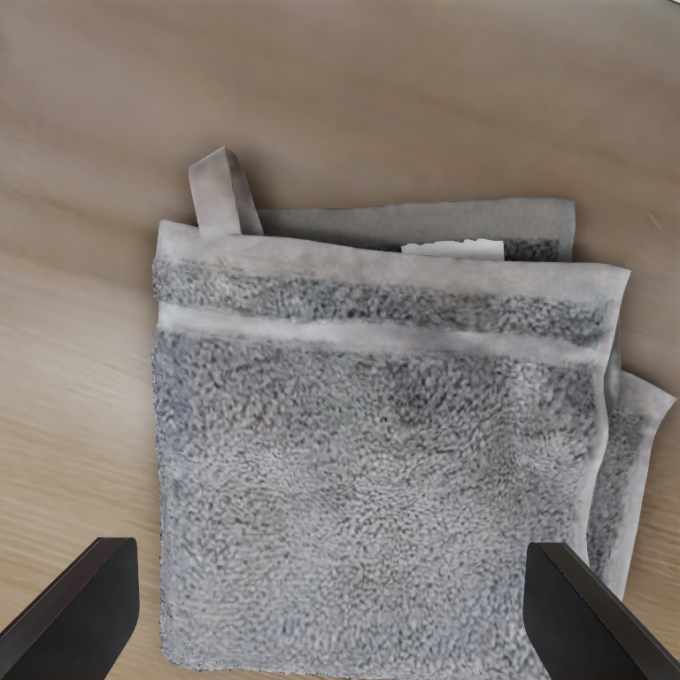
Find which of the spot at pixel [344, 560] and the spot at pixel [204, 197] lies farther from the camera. spot at pixel [344, 560]
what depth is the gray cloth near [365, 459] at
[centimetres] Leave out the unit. 14.9
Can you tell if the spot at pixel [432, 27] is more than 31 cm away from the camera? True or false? false
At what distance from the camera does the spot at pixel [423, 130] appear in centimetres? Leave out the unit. 15.5
